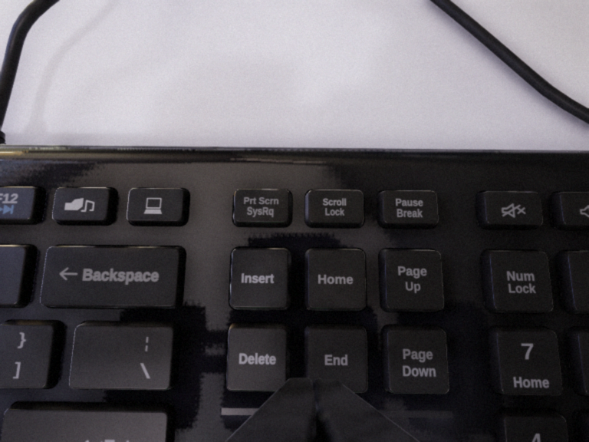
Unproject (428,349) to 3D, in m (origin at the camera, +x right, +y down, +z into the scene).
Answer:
(0.031, 0.030, 0.085)

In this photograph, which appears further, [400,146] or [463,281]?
[400,146]

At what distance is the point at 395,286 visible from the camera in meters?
0.087

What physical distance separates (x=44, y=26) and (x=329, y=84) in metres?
0.111

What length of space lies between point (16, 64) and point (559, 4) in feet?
0.653

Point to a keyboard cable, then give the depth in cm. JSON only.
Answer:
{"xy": [459, 13], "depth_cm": 13.4}

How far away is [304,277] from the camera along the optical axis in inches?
3.57

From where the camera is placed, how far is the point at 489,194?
9.1 cm

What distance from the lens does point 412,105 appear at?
5.05 inches

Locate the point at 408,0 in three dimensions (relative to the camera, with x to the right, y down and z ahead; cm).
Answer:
(4.5, -8.6, 14.1)

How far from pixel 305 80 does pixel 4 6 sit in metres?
0.122

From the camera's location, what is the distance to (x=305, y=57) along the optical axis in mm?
134

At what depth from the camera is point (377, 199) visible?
94 millimetres

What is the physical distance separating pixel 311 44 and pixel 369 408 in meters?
0.126

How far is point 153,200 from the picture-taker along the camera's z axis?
9.2 cm

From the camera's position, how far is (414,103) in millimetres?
129

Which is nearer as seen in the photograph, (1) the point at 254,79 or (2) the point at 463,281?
(2) the point at 463,281
